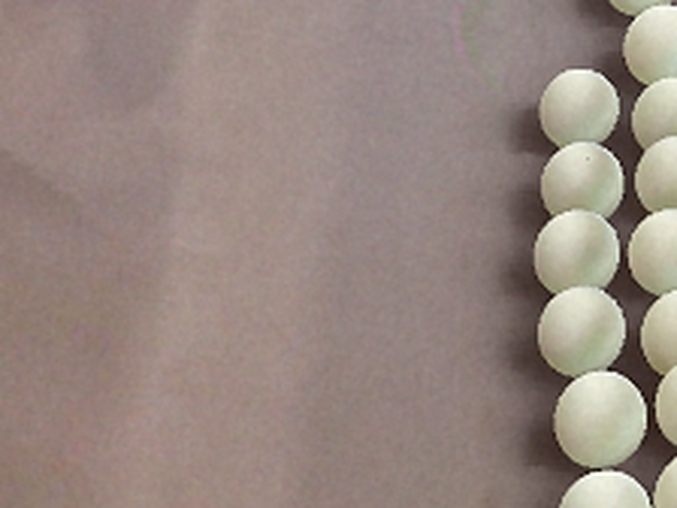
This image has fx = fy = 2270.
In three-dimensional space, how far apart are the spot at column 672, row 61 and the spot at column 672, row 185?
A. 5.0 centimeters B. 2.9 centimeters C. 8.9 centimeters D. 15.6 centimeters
B.

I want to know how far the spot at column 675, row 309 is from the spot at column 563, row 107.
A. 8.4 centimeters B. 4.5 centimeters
B.

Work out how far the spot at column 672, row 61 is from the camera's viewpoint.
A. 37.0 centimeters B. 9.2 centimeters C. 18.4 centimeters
A.

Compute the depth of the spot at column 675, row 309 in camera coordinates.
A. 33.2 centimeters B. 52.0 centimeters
A.

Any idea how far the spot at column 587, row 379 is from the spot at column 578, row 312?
1.2 centimeters

